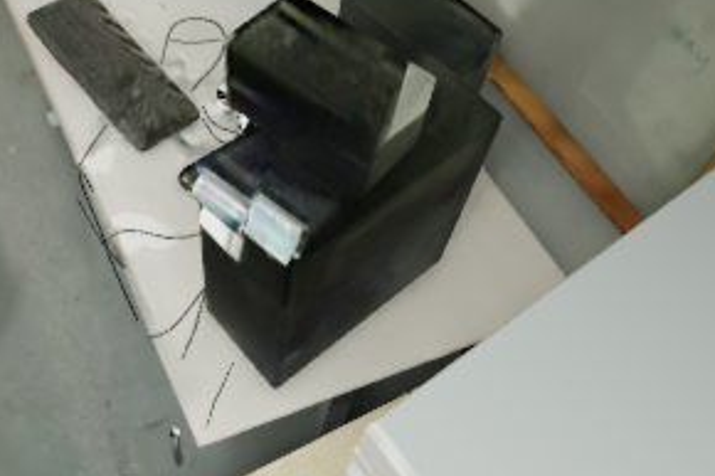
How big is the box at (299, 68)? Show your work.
Actual span ≈ 26.2 cm
Edges: (238, 27), (411, 145)
Span in the image = √((411 − 238)² + (145 − 27)²) = 209 px
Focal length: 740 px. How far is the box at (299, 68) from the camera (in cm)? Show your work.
Depth = focal length × actual span / span in the image = 740 × 26.2 / 209 = 92.8 cm
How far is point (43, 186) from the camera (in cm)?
216.4
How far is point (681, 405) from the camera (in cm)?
34.5
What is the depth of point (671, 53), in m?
1.082
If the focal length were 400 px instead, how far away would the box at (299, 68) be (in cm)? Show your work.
Depth = focal length × actual span / span in the image = 400 × 26.2 / 209 = 50.1 cm
